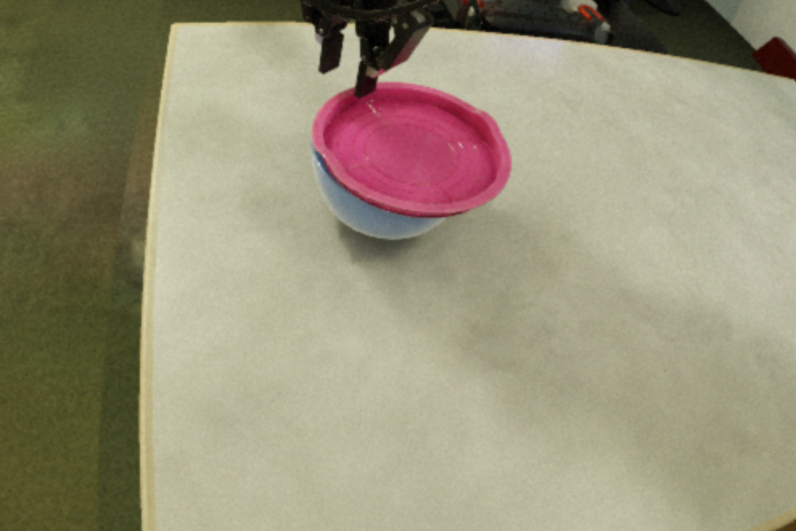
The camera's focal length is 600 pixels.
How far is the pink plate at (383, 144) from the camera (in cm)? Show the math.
True size ≈ 17.5 cm
Edges: (312, 125), (509, 174)
Apparent size = √((509 − 312)² + (174 − 125)²) = 203 px
Distance = focal length × true size / apparent size = 600 × 17.5 / 203 = 51.7 cm
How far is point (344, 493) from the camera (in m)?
0.399
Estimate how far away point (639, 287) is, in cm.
57.1
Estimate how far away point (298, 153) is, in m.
0.620
